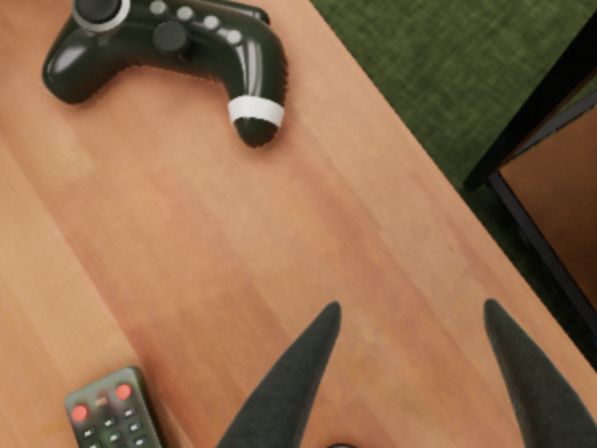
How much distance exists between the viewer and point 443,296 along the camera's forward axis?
9.95 inches

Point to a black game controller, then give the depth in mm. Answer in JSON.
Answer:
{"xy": [92, 52], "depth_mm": 304}

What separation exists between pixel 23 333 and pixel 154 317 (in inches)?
3.32

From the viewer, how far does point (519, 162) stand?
1.753 feet

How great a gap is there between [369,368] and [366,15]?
729mm

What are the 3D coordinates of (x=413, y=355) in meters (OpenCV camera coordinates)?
(0.078, 0.086, 0.254)

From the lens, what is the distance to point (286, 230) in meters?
0.285

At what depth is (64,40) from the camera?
30.1cm

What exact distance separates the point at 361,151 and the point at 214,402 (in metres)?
0.190

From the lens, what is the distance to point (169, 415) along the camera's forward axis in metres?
0.291

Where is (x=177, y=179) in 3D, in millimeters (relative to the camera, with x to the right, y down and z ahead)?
(-76, -33, 308)

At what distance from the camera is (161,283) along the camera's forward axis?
0.303 meters

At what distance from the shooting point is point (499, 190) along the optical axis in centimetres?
53.6

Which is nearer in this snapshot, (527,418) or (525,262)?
(527,418)

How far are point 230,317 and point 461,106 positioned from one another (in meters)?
0.618

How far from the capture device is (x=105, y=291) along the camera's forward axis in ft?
1.022

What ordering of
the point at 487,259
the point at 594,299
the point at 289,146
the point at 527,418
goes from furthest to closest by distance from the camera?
1. the point at 594,299
2. the point at 289,146
3. the point at 487,259
4. the point at 527,418

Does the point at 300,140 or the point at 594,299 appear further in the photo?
the point at 594,299
